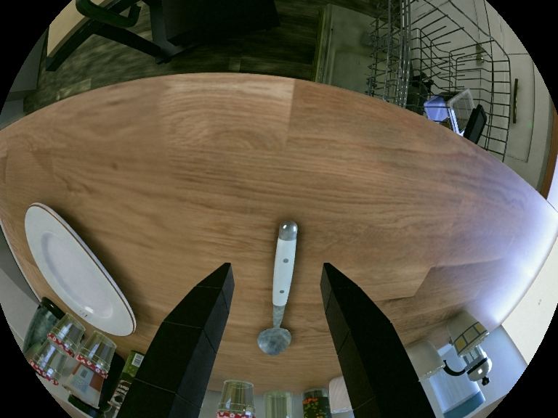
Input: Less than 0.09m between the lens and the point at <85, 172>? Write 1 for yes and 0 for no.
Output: 0
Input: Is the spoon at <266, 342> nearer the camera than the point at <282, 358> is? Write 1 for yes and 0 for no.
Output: 1
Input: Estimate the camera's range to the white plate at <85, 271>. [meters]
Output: around 0.177m
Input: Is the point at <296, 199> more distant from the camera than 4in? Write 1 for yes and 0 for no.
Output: 1
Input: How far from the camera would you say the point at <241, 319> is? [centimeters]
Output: around 20.9cm
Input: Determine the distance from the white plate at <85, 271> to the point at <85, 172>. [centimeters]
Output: around 15.0cm
